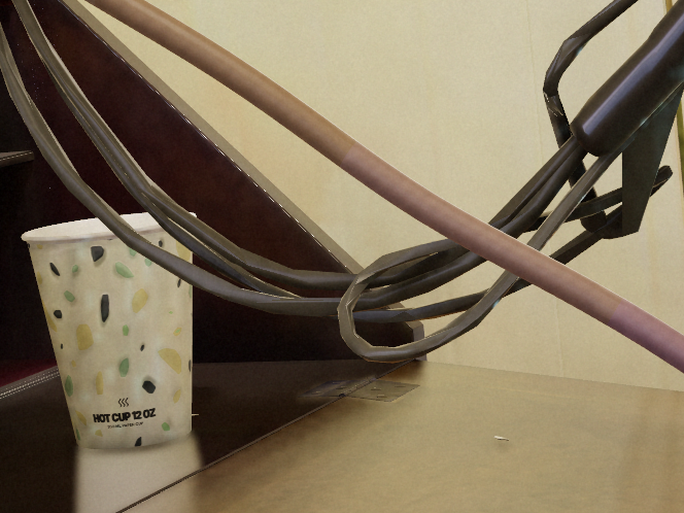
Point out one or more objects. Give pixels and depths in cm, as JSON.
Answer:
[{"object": "white patterned coffee cup", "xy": [125, 363], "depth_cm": 114.2}]

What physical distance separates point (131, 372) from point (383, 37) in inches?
27.62

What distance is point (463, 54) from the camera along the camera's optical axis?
176.7 centimetres

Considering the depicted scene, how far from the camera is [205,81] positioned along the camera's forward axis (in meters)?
1.86

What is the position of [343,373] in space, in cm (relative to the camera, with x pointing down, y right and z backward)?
(6.6, 0.1, -130.6)

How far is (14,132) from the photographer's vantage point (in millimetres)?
1417

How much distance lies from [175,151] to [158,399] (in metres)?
0.26

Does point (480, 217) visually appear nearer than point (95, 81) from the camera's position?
No

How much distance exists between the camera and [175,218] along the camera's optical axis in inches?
27.37

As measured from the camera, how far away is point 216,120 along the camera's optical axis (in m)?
1.87

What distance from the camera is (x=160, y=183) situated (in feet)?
4.53

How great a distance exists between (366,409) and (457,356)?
60.6cm

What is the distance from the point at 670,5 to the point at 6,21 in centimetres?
53.2

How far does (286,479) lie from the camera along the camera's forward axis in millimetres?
1075

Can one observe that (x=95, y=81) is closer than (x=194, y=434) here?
No

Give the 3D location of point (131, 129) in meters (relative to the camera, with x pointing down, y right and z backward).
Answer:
(-0.077, -0.127, -1.383)

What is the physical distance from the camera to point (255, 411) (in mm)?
1219

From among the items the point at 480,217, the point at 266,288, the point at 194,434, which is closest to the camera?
the point at 266,288
